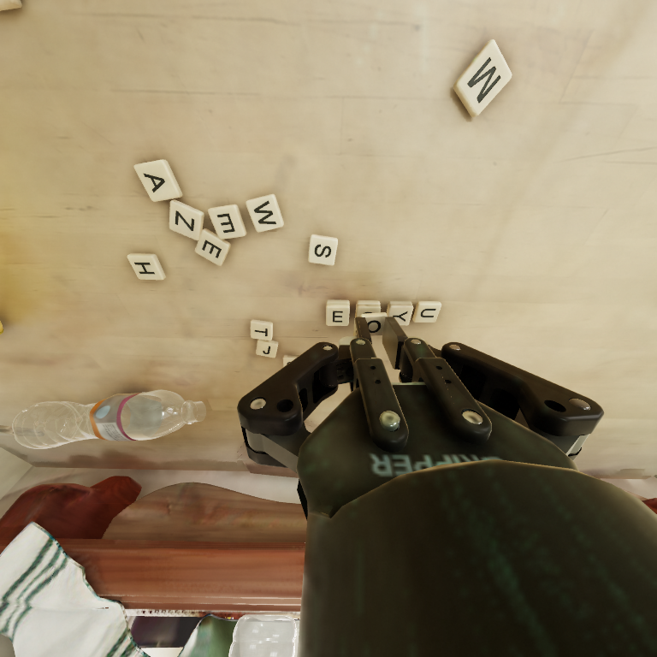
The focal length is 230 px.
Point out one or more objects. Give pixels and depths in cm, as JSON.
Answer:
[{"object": "letter tile", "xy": [167, 183], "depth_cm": 13.6}, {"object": "clear bottle", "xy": [60, 429], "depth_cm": 24.3}]

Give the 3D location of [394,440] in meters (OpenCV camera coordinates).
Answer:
(0.019, 0.032, 0.067)

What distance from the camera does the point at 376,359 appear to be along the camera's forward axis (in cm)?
10.2

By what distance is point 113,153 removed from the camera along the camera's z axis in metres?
0.132

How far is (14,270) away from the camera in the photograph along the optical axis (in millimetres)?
177

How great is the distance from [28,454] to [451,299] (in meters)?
0.648

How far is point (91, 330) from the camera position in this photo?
21.2 cm

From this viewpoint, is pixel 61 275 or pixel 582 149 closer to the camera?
pixel 582 149

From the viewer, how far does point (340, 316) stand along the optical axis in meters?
0.189

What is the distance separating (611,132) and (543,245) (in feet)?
0.199

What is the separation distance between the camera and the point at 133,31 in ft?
0.344

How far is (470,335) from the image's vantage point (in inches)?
8.32

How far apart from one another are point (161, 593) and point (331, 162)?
38.1cm

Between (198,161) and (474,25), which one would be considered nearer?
(474,25)

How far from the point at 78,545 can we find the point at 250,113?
1.360ft

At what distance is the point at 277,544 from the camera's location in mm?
247

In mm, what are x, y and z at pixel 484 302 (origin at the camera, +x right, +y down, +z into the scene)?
(128, -21, 190)

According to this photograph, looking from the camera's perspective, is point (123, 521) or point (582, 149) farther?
point (123, 521)
